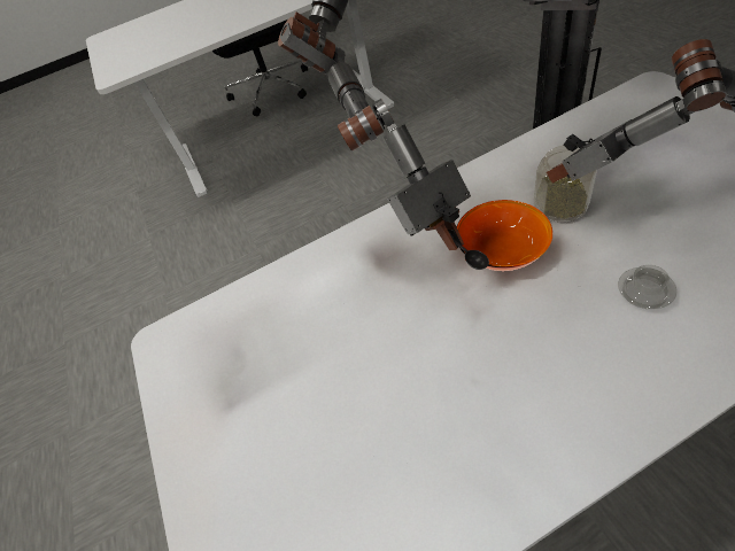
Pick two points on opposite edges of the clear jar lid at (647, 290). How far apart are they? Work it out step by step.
Real size: about 8.4 cm
Opposite edges: (647, 265), (647, 308)
Size in pixels = 308 - 265 = 43 px
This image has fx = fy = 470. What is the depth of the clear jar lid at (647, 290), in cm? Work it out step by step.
Depth = focal length * real size / size in pixels = 470 * 8.4 / 43 = 91.8 cm
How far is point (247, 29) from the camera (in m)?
2.22
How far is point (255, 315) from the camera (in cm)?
107.7
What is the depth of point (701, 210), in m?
1.02
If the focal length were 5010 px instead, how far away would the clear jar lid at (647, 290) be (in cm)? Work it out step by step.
Depth = focal length * real size / size in pixels = 5010 * 8.4 / 43 = 978.7 cm
